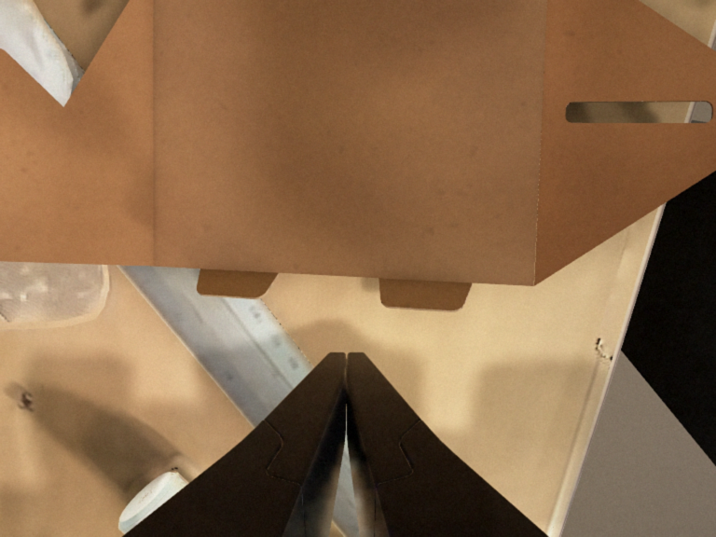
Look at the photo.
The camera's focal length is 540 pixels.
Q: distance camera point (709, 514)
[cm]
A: approx. 109.0 cm
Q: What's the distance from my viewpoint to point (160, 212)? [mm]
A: approx. 148 mm
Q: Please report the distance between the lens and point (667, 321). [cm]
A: approx. 30.2 cm
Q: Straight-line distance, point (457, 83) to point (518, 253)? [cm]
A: approx. 4.3 cm
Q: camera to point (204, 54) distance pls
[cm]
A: approx. 14.3 cm
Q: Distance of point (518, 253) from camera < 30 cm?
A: yes
